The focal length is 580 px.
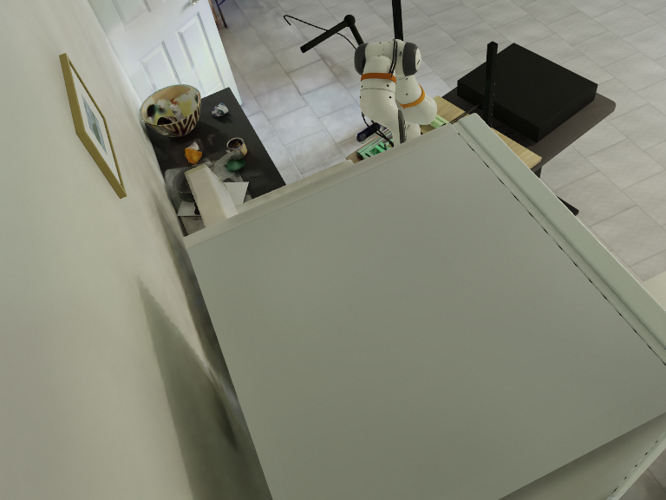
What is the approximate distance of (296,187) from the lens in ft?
7.912

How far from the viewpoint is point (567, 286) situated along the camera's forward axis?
106.8 cm

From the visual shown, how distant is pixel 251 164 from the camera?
2.785m

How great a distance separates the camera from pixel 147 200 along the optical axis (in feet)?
6.442

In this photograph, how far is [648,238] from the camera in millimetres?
3063

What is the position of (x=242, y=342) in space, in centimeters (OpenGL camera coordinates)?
(-17.3, -17.6, -110.9)

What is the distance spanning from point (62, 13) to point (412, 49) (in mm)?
1144

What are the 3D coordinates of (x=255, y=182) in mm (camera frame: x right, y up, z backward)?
(-361, 313, -2708)

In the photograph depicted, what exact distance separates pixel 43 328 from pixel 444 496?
620 mm

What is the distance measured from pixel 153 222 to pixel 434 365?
1171 mm

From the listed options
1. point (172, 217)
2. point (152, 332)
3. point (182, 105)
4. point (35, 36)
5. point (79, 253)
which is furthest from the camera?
point (182, 105)

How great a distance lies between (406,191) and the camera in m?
1.267

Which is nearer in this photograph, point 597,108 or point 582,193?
point 597,108

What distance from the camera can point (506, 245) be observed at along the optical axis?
1.143m

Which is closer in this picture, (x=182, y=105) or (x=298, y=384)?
(x=298, y=384)

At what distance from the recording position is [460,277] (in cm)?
111.7

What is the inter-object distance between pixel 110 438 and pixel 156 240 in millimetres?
1115
